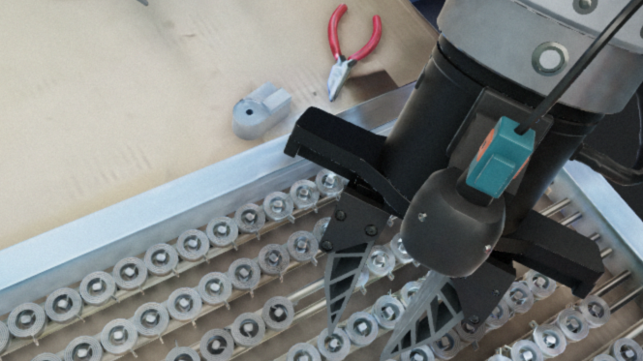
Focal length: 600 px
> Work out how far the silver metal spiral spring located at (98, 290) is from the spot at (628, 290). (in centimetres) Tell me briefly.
Roughly 37.1cm in a straight line.
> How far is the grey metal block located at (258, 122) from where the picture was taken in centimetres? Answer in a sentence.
It's 46.2cm away.
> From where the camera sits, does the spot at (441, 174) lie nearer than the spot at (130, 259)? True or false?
True.
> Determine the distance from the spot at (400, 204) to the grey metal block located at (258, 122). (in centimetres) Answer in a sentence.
I get 24.6cm.
